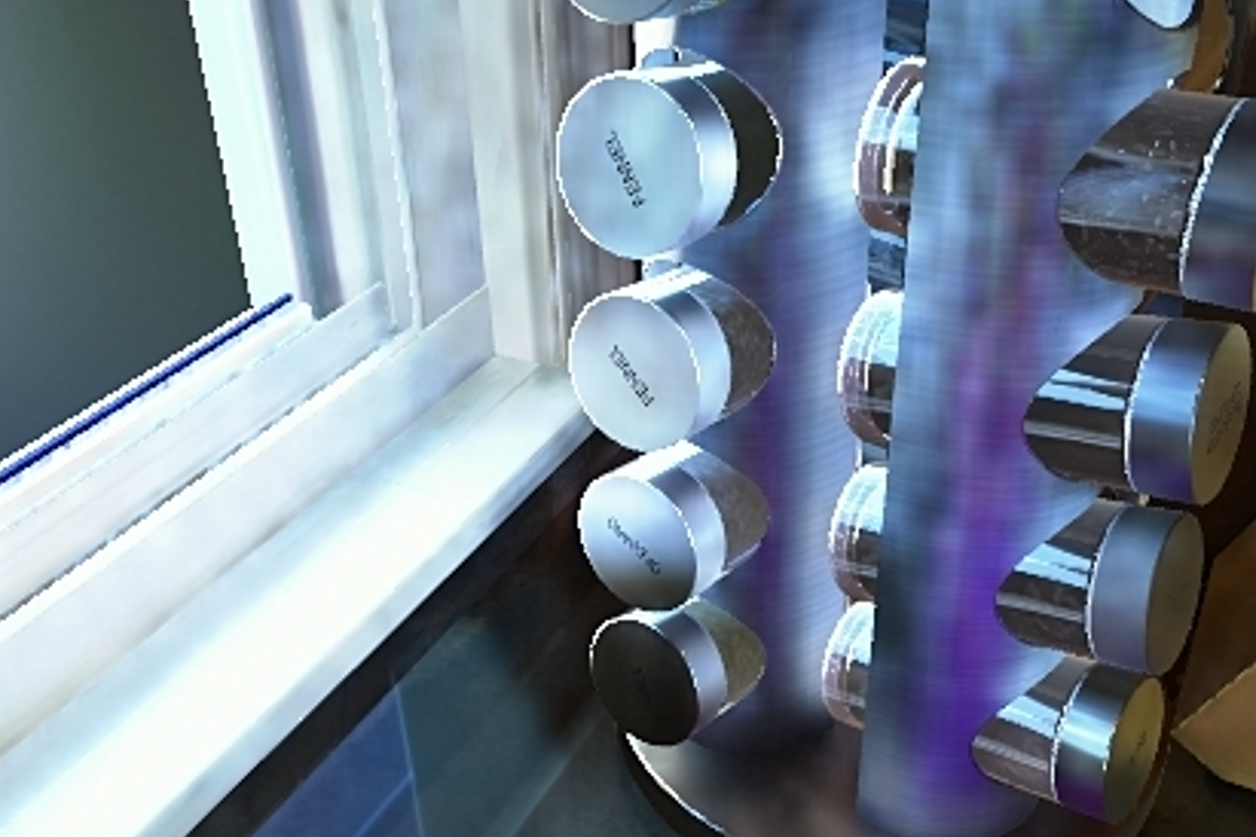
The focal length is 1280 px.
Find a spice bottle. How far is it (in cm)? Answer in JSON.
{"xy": [1141, 166], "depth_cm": 26.8}
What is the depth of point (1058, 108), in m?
0.267
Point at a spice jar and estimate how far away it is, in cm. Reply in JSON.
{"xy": [667, 361], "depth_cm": 32.5}
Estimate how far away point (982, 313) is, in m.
0.296
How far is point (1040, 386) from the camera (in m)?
0.304
